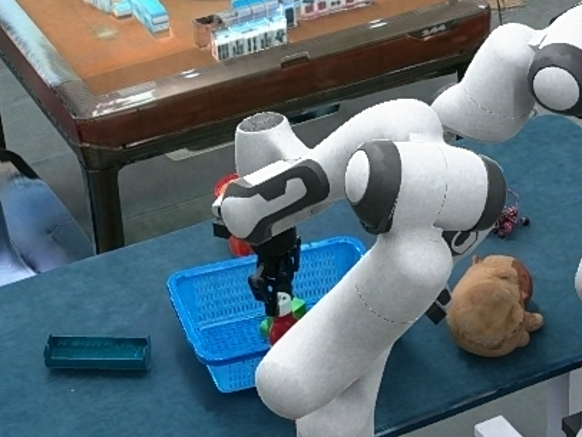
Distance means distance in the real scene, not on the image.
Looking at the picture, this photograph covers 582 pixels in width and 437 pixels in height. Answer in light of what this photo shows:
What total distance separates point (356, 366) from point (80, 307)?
0.95 m

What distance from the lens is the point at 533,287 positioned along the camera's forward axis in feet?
11.29

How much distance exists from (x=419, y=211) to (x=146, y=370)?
950 mm

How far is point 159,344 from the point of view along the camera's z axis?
337.6 centimetres

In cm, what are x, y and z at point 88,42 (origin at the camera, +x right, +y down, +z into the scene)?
(-44.2, -38.4, 431.2)

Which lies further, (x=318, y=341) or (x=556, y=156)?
(x=556, y=156)

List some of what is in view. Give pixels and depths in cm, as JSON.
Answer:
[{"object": "blue basket", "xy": [220, 370], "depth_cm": 320.0}, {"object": "brown animal figurine", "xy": [488, 325], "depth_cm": 322.5}, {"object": "dark teal trough holder", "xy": [106, 350], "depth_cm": 334.8}]

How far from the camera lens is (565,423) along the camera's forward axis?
121.88 inches

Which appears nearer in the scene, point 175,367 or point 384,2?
point 175,367

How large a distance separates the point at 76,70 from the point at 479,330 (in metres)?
1.34

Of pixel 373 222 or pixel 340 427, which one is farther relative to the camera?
pixel 340 427

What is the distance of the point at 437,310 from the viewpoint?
3118mm

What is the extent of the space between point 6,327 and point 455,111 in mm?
997

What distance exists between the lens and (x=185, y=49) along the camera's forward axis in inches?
167.54

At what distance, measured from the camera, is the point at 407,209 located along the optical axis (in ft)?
8.19

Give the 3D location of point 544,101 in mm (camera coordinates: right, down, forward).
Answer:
(349, -162, 2710)

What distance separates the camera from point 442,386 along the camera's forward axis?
3.23 m

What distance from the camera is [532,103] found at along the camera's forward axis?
9.302 feet
